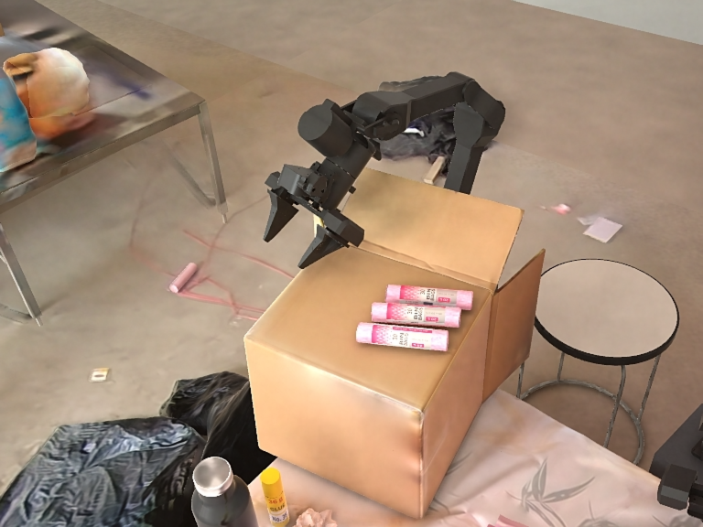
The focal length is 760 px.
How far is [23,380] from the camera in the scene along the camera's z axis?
6.803 feet

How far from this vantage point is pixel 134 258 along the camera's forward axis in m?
2.451

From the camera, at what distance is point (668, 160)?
2.684m

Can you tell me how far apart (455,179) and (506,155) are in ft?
4.906

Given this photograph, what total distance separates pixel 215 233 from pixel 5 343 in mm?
725

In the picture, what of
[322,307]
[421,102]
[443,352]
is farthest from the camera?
[421,102]

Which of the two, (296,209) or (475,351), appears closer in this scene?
(475,351)

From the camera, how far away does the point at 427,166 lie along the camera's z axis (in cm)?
275.4

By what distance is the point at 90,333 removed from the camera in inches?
86.51

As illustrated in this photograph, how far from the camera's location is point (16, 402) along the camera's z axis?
201.5cm

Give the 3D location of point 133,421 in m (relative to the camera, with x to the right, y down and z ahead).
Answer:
(-0.551, 0.399, 1.907)

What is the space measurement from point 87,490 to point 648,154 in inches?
84.68

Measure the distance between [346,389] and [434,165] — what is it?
1.789 metres

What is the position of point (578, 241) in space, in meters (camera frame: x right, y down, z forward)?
(0.716, -0.071, 2.376)

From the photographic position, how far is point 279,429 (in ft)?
3.781

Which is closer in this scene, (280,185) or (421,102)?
(280,185)

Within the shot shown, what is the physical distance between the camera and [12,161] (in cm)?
198.0
